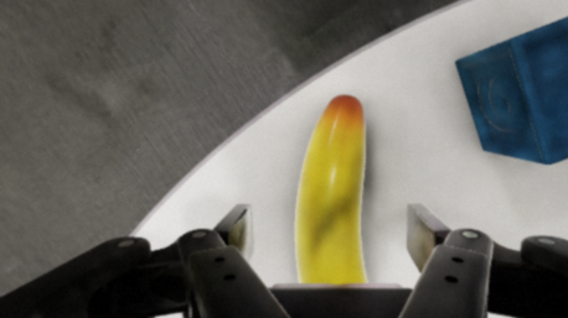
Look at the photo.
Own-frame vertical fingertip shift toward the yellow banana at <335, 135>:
Up
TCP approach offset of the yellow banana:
1.2 centimetres
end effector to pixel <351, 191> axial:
0.9 centimetres
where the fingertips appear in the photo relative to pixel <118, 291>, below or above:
Above
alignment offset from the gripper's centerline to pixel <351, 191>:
Right: 1.2 centimetres and up: 1.2 centimetres
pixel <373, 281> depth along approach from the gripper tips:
4.0 centimetres
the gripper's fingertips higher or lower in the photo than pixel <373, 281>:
Higher
